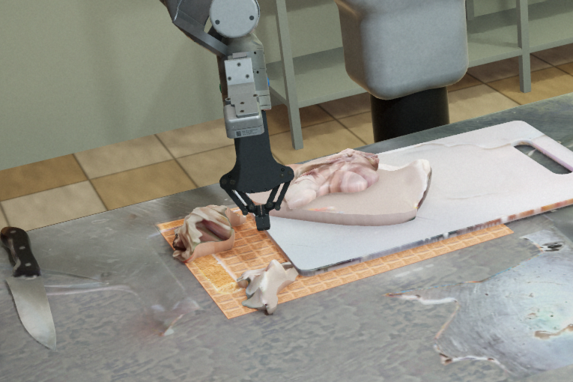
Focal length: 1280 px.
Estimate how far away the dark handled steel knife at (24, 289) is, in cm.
155.2
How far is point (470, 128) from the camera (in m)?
1.954
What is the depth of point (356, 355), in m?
1.398
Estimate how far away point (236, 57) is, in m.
1.495
